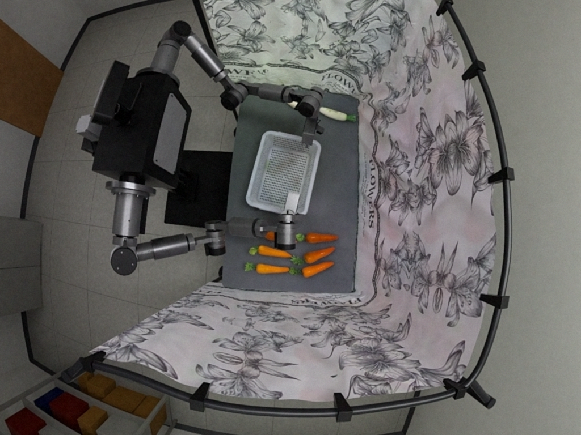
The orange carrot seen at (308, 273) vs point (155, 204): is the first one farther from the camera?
no
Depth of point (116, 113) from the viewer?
I'd say 48.9 centimeters.
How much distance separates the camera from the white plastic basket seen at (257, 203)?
I'd say 103.3 centimeters.
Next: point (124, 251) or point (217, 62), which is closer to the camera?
Point (124, 251), I think.
